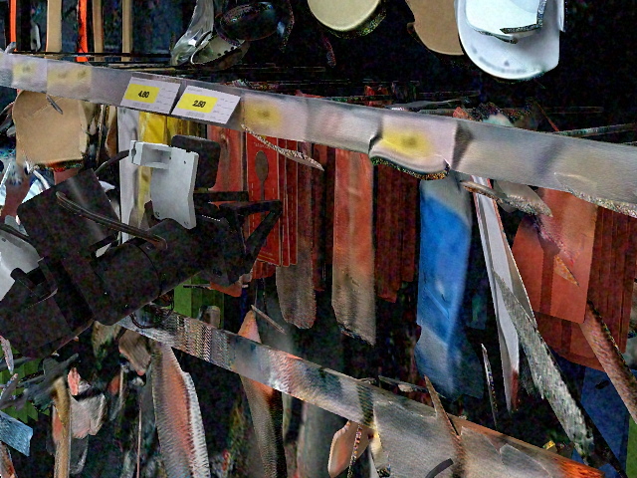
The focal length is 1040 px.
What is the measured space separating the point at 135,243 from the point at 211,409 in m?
0.66

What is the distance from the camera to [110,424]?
5.612ft

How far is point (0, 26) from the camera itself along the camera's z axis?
171.2 cm

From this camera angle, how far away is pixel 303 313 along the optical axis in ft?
3.46

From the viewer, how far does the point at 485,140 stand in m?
0.74

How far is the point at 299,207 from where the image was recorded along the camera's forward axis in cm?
103.3

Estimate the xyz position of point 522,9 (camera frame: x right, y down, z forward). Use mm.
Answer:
(160, -180, 816)

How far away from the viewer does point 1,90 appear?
1.75 metres

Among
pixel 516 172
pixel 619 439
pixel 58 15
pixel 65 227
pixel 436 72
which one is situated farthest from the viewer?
pixel 58 15

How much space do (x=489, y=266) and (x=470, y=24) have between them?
20.5 cm

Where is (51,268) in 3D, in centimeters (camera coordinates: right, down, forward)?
(-22.8, 2.5, 88.5)

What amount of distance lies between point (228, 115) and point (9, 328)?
264mm

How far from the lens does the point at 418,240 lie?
1.19 meters

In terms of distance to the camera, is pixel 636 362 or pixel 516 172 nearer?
pixel 516 172

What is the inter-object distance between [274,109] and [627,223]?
0.30 m

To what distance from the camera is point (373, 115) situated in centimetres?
80.1

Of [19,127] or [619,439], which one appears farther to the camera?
[19,127]
